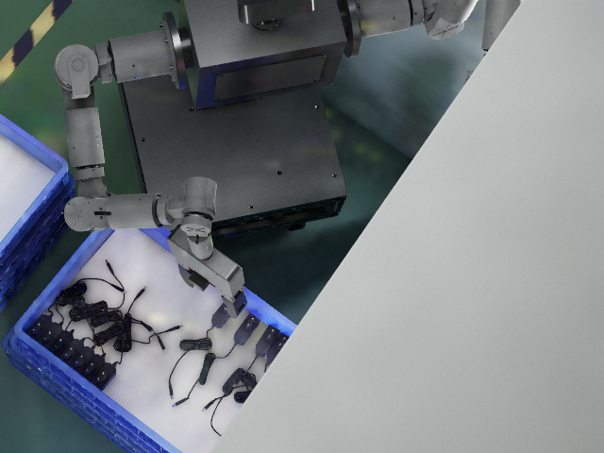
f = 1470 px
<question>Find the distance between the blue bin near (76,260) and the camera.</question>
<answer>about 3.57 m</answer>
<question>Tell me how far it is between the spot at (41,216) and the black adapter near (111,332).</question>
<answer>about 0.41 m</answer>
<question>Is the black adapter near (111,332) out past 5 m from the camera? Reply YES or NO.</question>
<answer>NO</answer>
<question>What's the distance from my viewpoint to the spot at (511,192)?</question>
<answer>about 2.59 m</answer>
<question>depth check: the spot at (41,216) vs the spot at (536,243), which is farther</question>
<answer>the spot at (41,216)</answer>
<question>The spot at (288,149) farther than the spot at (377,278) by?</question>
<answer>about 1.38 m</answer>
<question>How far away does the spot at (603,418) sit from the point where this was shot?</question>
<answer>about 2.49 m</answer>
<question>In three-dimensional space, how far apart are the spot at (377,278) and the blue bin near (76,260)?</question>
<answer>about 1.25 m</answer>
